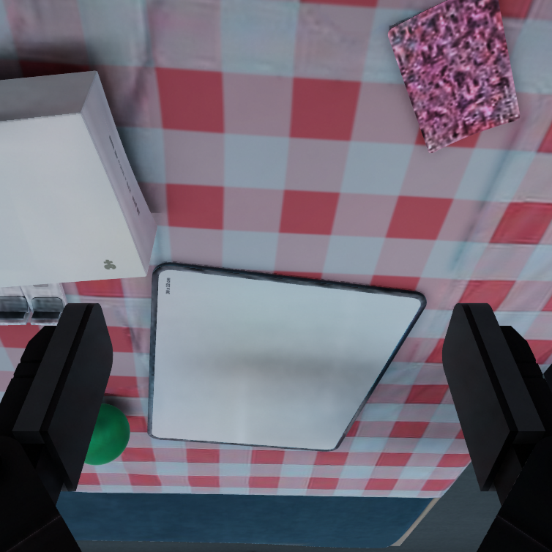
The camera is separated from the white board at [219, 370] by 21.1 in.
The camera is separated from the pink card at [436, 47] by 11.9 in.
The camera is separated from the surface at [126, 300] by 18.2 in.
